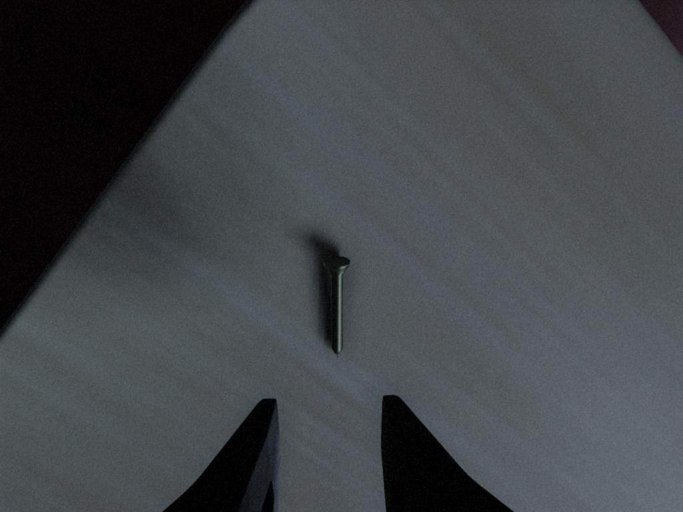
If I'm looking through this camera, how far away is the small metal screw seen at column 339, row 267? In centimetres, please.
12.1
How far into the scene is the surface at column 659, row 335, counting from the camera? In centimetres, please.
14.2
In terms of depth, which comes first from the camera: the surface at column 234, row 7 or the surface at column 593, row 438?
surface at column 593, row 438
